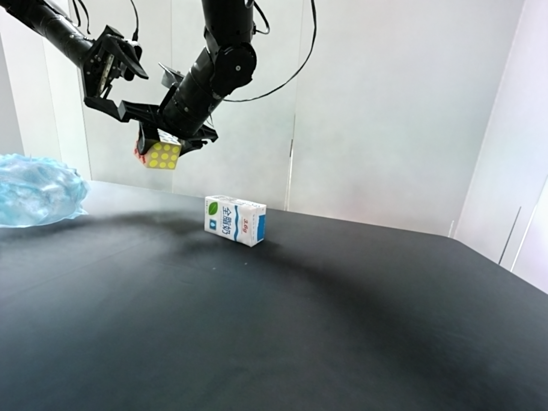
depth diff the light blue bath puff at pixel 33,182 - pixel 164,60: -30.5 cm
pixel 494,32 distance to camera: 38.1 cm
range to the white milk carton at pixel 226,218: 33.2 cm
